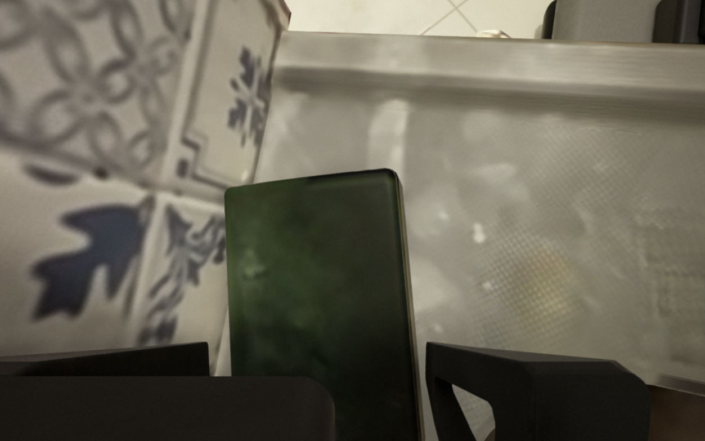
Query: What's the depth to the surface at x=630, y=388?
Result: approximately 6.5 cm
Query: What's the depth to the surface at x=430, y=392?
Result: approximately 13.2 cm
Query: What's the depth to the surface at x=310, y=254?
Result: approximately 13.9 cm
Query: What's the depth to the surface at x=373, y=427?
Result: approximately 13.0 cm
Query: What's the depth to the surface at x=657, y=383?
Result: approximately 13.8 cm
